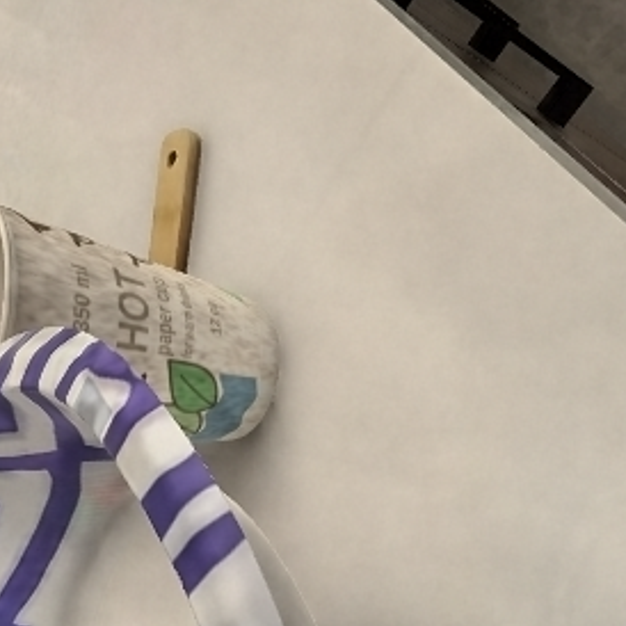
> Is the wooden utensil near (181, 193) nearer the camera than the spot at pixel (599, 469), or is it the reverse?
spot at pixel (599, 469)
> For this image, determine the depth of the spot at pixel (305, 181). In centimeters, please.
33
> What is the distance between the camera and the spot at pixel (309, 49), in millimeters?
340
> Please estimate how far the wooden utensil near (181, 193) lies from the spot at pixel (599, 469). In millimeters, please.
241
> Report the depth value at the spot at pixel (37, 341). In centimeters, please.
13
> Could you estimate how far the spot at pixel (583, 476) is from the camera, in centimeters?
21
